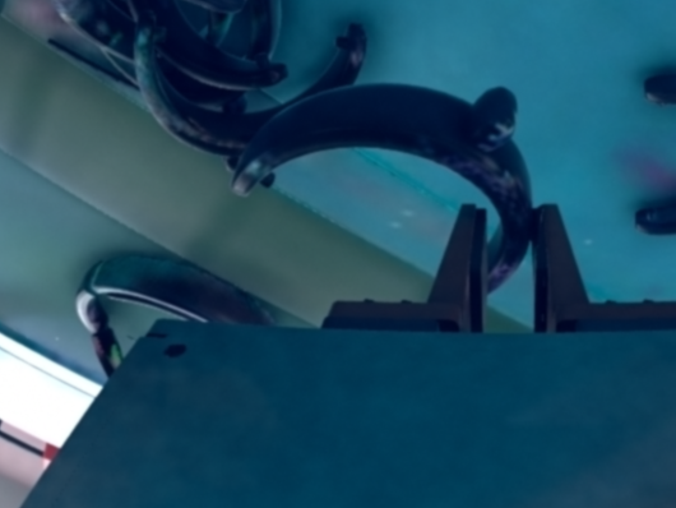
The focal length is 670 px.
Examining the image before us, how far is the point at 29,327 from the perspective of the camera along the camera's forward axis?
1.924 feet

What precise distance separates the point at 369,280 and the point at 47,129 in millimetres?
207

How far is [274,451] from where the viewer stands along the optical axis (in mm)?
101

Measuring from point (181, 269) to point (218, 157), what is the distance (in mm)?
110

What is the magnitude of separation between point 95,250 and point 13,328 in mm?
223

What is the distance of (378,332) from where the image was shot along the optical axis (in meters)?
0.126

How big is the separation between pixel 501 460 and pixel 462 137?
3.56 inches

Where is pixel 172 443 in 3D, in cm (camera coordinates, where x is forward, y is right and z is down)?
(10.5, -2.7, 3.0)

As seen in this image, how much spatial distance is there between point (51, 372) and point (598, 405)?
0.639 metres

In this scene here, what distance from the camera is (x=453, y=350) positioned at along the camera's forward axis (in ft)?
0.386

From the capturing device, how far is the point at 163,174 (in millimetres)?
364

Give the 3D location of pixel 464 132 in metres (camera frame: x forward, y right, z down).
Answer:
(0.162, 0.031, -0.030)

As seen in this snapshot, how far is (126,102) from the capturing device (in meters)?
0.327

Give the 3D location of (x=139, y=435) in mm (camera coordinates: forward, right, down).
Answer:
(107, -34, 30)

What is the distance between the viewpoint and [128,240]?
0.429 metres

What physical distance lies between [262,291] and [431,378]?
0.331 m

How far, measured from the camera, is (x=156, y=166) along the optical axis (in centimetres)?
36.0

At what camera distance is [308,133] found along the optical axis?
0.168 metres
